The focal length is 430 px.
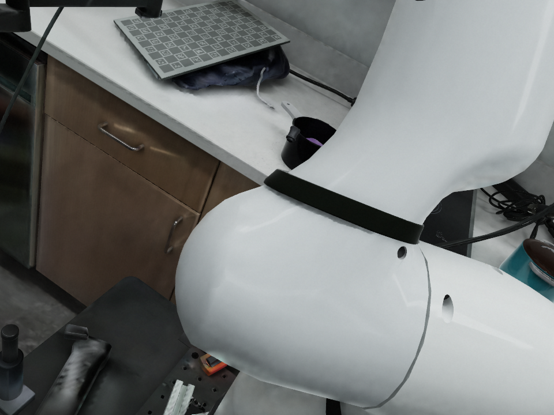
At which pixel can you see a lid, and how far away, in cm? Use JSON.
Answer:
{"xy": [536, 247], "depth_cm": 82.1}

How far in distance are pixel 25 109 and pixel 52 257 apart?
0.483 metres

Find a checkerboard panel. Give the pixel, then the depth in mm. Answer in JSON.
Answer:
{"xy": [177, 35], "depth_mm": 1063}

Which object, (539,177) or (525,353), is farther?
(539,177)

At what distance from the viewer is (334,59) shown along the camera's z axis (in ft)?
4.243

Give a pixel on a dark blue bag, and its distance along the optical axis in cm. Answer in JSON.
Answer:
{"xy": [259, 68], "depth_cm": 107.8}

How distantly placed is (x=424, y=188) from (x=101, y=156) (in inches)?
37.06

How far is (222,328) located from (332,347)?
5.6 cm

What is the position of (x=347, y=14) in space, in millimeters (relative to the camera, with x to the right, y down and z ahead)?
(200, -550, 1241)

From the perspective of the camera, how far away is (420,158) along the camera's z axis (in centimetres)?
22.0

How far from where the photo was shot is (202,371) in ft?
1.992

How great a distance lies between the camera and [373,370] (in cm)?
22.4

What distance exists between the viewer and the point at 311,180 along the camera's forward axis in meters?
0.236

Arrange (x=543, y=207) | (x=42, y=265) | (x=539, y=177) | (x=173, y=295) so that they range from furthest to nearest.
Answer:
1. (x=42, y=265)
2. (x=539, y=177)
3. (x=173, y=295)
4. (x=543, y=207)

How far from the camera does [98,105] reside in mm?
944

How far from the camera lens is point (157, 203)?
100.8cm

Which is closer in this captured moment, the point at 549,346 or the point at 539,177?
the point at 549,346

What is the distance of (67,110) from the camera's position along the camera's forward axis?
991mm

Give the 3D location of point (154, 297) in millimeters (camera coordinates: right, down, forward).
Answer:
(-194, 143, 683)

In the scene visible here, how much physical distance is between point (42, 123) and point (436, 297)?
1.081m
